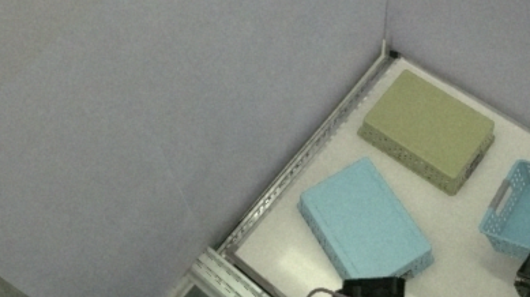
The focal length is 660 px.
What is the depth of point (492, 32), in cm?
154.7
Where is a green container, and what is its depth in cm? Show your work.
Pixel: (432, 139)
Opposite edges: (380, 99), (479, 163)
Apparent size = √((479 - 380)² + (163 - 99)²) = 118 px
Real size ≈ 29.5 cm
Distance from the camera = focal length × real size / apparent size = 660 × 29.5 / 118 = 165.0 cm
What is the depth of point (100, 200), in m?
1.068
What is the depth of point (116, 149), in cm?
102.9
